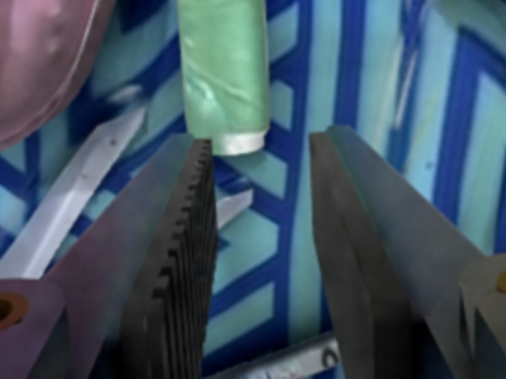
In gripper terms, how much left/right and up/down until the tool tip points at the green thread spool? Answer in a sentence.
Move 0.007 meters left and 0.027 meters up to align with the green thread spool.

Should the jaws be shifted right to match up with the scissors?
No

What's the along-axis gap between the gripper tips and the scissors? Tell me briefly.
0.061 meters in the pointing direction.

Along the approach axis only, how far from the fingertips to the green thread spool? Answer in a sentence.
That'd be 0.042 meters.

